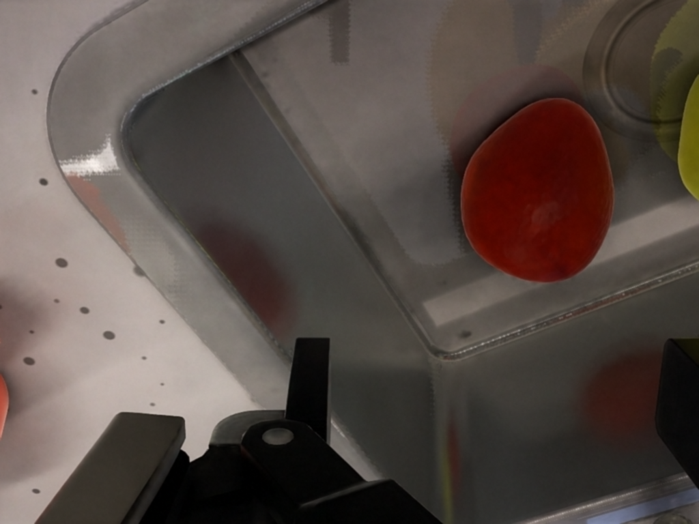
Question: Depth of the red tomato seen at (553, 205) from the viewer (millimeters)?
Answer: approx. 202 millimetres

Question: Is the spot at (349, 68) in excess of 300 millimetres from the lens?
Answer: no

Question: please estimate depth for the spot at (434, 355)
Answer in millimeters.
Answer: approx. 280 millimetres

